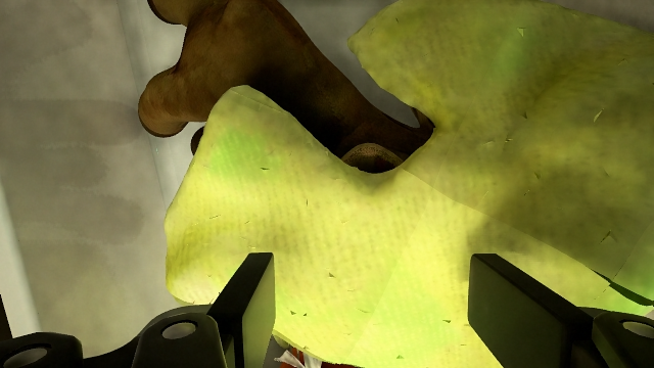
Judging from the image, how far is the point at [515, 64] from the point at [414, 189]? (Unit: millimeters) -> Roughly 46 mm
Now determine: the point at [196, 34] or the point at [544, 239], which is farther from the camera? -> The point at [196, 34]
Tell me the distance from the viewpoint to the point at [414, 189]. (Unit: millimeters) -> Roughly 104 mm
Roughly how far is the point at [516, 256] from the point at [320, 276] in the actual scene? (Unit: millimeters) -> Roughly 61 mm
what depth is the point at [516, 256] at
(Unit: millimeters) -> Roughly 98 mm
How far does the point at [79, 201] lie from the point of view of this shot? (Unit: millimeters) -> Roughly 160 mm
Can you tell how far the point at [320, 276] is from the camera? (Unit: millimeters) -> Roughly 113 mm
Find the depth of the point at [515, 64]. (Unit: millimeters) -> Roughly 96 mm
